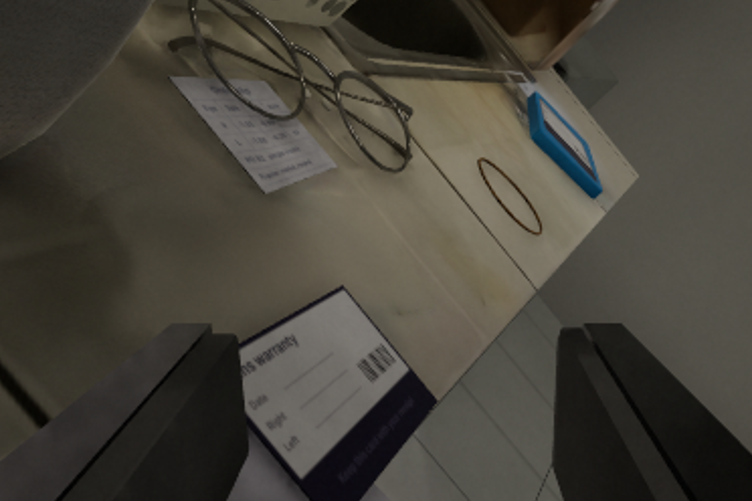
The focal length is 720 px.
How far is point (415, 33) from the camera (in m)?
0.804
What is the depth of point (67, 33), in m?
0.148
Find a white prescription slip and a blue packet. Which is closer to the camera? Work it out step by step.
White prescription slip: pixel (273, 158), depth: about 28.8 cm
Blue packet: pixel (562, 140), depth: about 68.4 cm
Comparison: 28.8 < 68.4
Closer: white prescription slip
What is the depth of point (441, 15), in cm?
79.1
